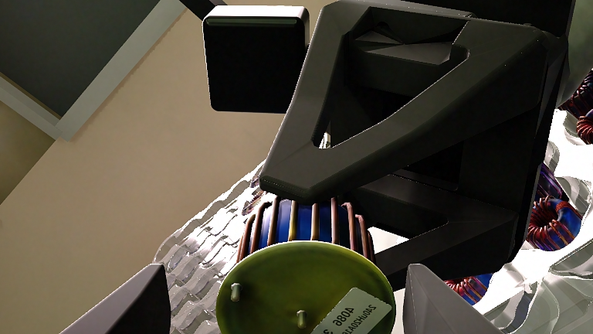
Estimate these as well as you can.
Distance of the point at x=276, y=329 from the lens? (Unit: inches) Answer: 4.7in.
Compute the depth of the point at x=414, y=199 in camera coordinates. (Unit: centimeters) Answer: 18.6cm.
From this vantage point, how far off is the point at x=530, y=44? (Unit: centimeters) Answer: 14.6cm.
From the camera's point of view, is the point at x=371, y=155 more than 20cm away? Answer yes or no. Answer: No.
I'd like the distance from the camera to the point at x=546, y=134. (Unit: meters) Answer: 0.186m.
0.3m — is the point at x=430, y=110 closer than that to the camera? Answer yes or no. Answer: Yes.
